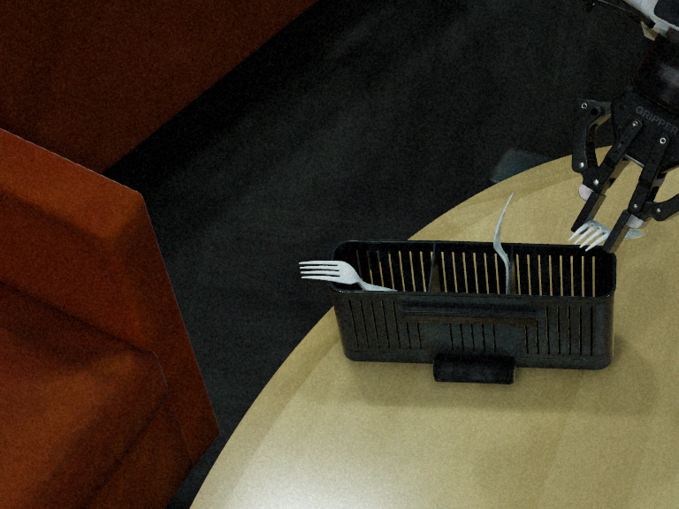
Query: Would you say the white fork seen at (497, 233) is behind the point at (247, 159), depth-wise, from the camera's view?
Result: no
Query: Please compute the straight-line distance between the white fork seen at (497, 233) and the black utensil holder seen at (479, 334). Measure in m.
Result: 0.10 meters
Query: Give me the depth of the black utensil holder seen at (479, 334). Measure in m.
Result: 1.66 meters
Query: whats closer to the camera the point at (108, 160) or the point at (647, 106)
Result: the point at (647, 106)
Query: Estimate the distance from the camera to the point at (123, 222). Measure in m.
Result: 1.78 meters
Query: Let me check the distance from the point at (123, 222) to the point at (180, 91). Measure in m.
Result: 0.72 meters
Query: Find the depth of the point at (180, 91). Measure in m.
Result: 2.47 meters
